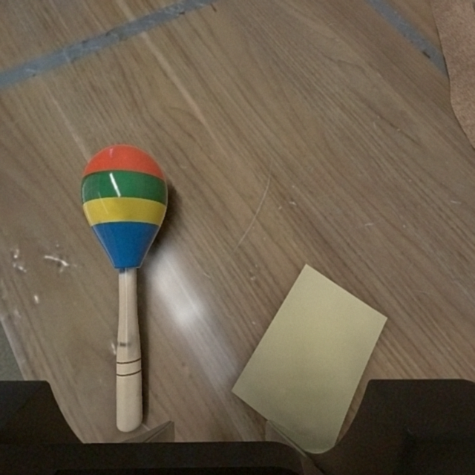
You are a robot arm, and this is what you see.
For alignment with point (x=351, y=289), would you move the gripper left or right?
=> Right.
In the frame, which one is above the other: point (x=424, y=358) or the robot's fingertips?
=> Point (x=424, y=358).
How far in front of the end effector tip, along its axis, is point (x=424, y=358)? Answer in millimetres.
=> 62 mm.
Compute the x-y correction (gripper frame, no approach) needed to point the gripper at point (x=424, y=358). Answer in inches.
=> Right by 5.9 in, down by 0.5 in.
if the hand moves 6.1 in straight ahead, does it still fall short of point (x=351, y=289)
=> Nope.
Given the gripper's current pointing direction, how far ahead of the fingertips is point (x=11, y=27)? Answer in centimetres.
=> 22.7 cm.
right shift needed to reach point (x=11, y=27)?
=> Nope.
